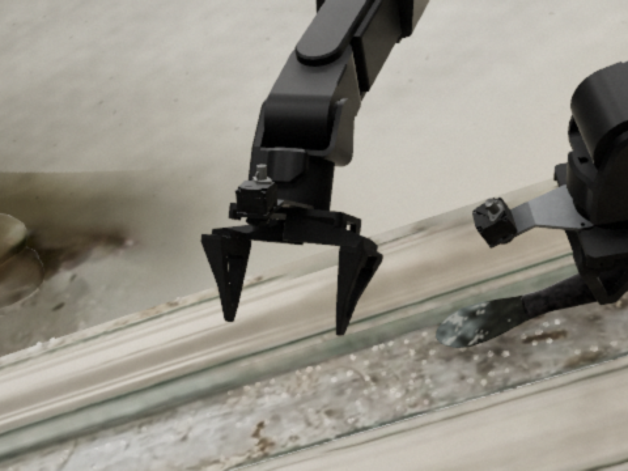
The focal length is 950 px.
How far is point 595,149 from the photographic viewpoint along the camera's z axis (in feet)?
2.109

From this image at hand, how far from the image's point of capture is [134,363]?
97.1cm

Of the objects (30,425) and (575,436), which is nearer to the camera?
(575,436)

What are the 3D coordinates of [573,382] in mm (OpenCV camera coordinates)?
(216, 122, 787)

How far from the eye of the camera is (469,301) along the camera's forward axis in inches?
34.52

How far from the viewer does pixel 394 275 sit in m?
0.923

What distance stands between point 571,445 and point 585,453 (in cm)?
1.4

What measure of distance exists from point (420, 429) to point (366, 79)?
0.323m

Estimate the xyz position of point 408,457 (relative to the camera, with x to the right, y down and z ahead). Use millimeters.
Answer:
(79, 186, 796)

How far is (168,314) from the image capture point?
1000 mm

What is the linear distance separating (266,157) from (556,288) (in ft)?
0.881

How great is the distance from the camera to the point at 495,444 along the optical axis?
2.541 ft

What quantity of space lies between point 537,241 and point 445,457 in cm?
23.2

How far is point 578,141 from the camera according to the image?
70.2 cm

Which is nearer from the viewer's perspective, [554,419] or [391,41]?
[554,419]

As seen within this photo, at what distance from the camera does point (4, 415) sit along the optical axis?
0.989 m

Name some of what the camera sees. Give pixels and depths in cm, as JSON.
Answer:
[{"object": "long cream molding", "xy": [15, 395], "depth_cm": 99.9}, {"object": "black tapered cylinder", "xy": [466, 323], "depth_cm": 82.3}, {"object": "long grey-green strip", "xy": [41, 428], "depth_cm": 95.7}]

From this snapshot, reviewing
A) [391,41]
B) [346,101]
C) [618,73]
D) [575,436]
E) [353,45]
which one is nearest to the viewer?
[618,73]
